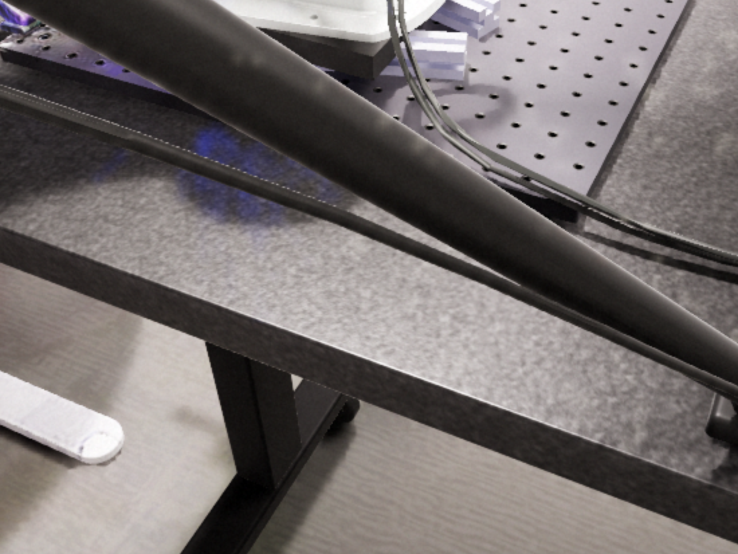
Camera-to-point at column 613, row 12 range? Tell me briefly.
About 0.705 metres from the camera.

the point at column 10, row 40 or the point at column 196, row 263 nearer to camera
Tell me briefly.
The point at column 196, row 263, I think.

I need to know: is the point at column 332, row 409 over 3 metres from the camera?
No.

